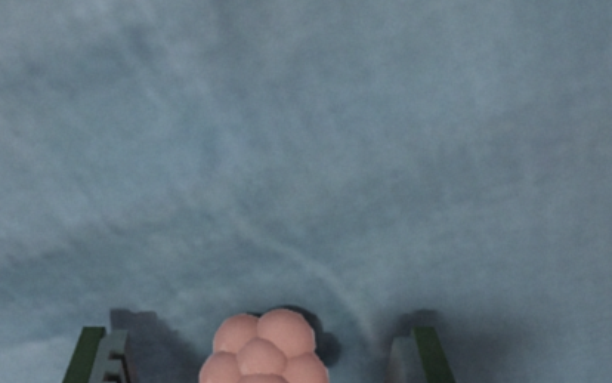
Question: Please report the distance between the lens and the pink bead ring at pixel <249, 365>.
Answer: 8.8 cm

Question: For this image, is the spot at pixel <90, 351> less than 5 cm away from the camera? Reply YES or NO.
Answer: NO

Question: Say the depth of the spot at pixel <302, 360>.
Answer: 9.0 cm

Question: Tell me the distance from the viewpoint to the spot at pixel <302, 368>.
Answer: 8.9 cm

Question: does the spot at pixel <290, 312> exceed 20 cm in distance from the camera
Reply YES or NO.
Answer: NO

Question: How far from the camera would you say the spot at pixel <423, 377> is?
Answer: 8.5 cm

